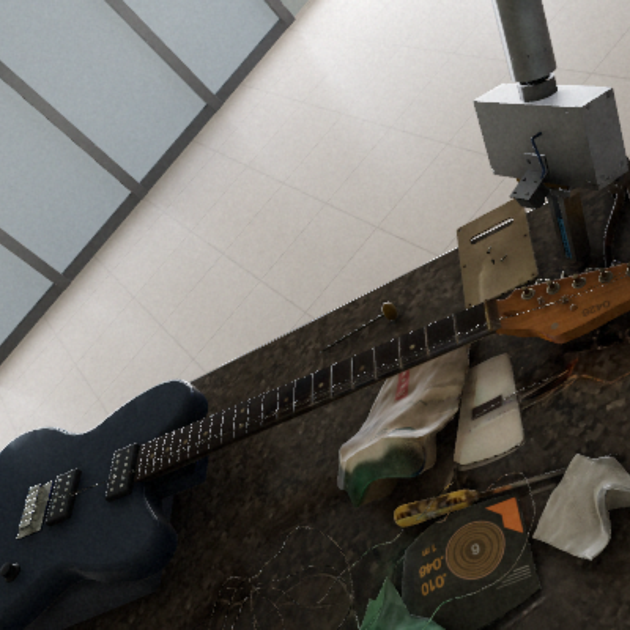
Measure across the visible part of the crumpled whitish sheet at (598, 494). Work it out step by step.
True size ≈ 8.7 cm
Edges: (565, 551), (618, 461)
Size in the image = √((618 − 565)² + (551 − 461)²) = 104 px
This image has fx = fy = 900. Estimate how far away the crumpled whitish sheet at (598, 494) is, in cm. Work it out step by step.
Depth = focal length × true size ÷ size in the image = 900 × 8.7 ÷ 104 = 75.3 cm
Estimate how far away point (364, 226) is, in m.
2.673
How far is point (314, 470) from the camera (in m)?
1.006
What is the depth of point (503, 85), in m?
0.917
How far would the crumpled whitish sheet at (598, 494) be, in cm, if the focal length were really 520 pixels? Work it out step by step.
Depth = focal length × true size ÷ size in the image = 520 × 8.7 ÷ 104 = 43.5 cm
